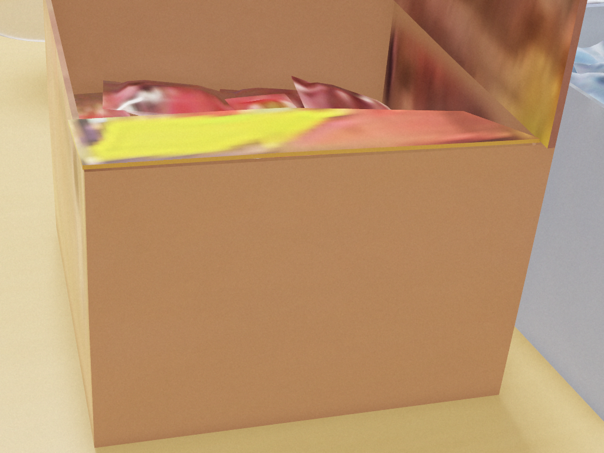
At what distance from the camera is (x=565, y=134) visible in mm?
278

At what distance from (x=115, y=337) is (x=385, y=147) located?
0.074m

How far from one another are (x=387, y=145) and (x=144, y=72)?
0.106 m

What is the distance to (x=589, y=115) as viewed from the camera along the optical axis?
0.268m

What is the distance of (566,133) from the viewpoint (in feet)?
0.912

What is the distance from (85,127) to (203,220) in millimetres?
32

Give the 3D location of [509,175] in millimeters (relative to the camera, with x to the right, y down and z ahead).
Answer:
(48, -12, 249)

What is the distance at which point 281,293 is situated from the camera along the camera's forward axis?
250 mm

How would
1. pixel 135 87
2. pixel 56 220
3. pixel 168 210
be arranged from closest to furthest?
pixel 168 210 → pixel 135 87 → pixel 56 220

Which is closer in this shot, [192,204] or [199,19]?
[192,204]

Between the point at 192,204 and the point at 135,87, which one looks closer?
the point at 192,204

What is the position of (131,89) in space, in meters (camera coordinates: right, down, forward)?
(-0.047, -0.038, 0.301)

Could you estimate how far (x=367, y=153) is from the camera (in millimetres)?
236

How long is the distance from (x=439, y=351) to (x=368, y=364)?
0.062 feet

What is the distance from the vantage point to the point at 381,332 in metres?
0.265

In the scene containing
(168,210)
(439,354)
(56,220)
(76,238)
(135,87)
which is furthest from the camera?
(56,220)

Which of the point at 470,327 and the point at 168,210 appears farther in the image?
the point at 470,327

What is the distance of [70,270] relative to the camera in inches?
11.29

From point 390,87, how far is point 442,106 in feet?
0.121

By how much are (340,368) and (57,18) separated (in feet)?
0.413

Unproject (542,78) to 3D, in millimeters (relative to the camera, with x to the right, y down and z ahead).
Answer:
(54, -33, 243)

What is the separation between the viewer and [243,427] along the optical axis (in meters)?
0.270

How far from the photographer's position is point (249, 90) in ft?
1.047
